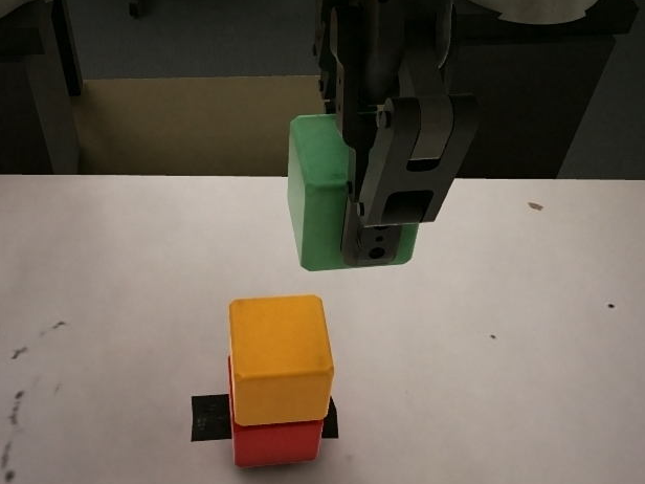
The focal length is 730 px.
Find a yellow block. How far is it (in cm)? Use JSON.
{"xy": [272, 373], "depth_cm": 34.1}
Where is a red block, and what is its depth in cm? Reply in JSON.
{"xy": [261, 445], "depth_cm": 39.1}
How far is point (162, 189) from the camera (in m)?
0.554
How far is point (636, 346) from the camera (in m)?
0.475
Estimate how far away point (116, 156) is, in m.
0.818
